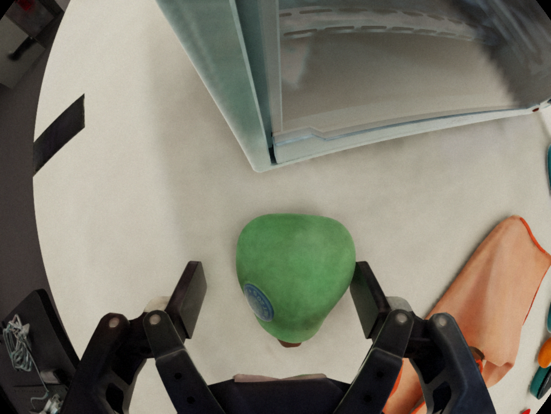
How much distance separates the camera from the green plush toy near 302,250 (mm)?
95 mm.
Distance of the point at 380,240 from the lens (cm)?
15.3 cm.
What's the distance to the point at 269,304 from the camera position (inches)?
3.7 in.
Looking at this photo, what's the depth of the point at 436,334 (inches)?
2.5 in.
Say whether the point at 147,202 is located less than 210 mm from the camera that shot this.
Yes.
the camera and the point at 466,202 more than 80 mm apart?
Yes.
